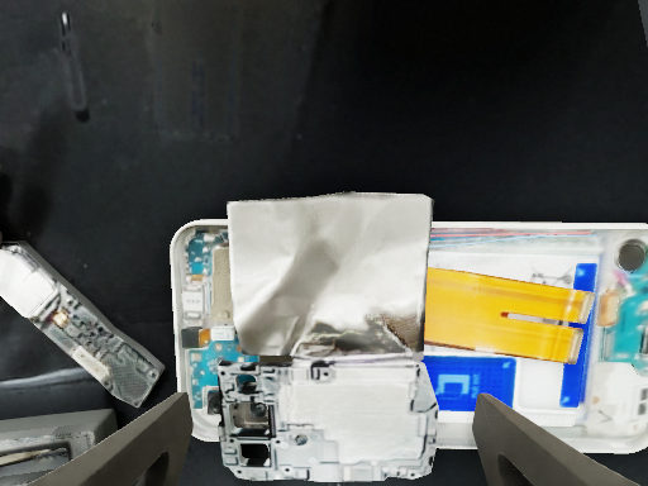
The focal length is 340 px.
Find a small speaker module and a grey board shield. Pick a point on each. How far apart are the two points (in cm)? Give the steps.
Small speaker module: at (80, 314), depth ≈ 11.8 cm
Grey board shield: at (363, 385), depth ≈ 10.8 cm
Gap across the image ≈ 9.9 cm
Depth gap = 11.8 - 10.8 = 1.0 cm
Distance = sqrt(gap across the image^2 + depth gap^2) = sqrt(9.9^2 + 1.0^2) = 10.0 cm
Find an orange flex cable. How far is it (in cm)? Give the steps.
Position in the image: (461, 314)
Edge pixels: (501, 355), (511, 278)
Span in pixels = sqrt((511 - 501)^2 + (355 - 278)^2) = 78 px
Real span ≈ 2.5 cm
Distance = focal length * real span / span in pixels = 340 * 2.5 / 78 = 10.9 cm
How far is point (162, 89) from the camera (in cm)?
11.2
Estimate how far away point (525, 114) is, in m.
0.11
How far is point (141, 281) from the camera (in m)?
0.12
